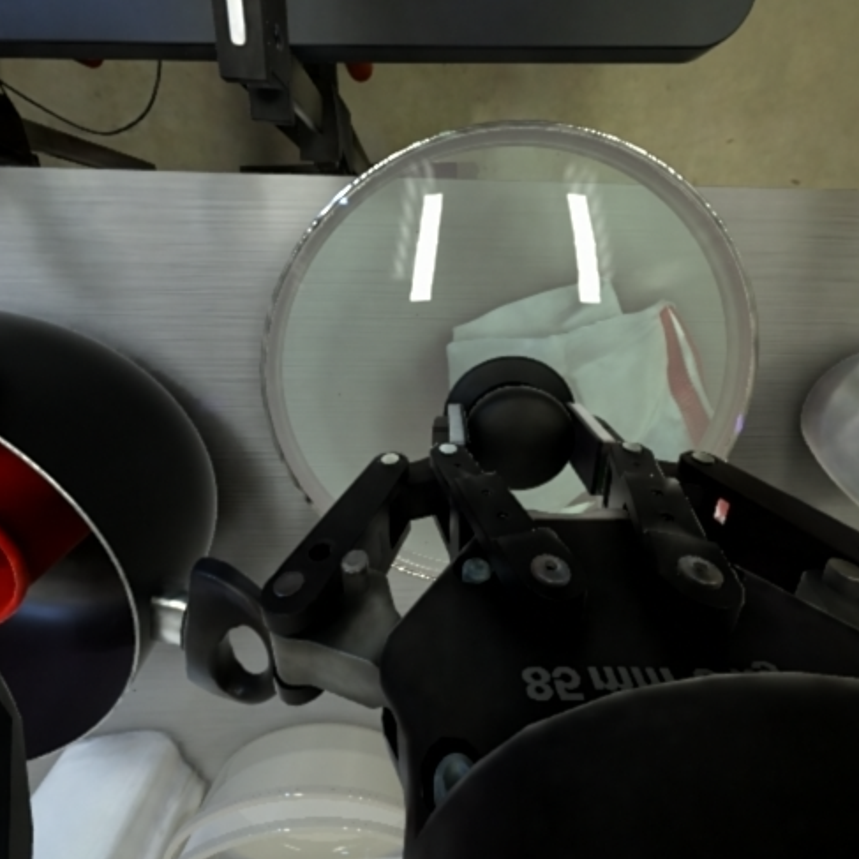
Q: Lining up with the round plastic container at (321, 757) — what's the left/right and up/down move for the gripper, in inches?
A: left 5 inches / down 14 inches
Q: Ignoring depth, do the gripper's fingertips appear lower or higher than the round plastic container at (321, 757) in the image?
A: higher
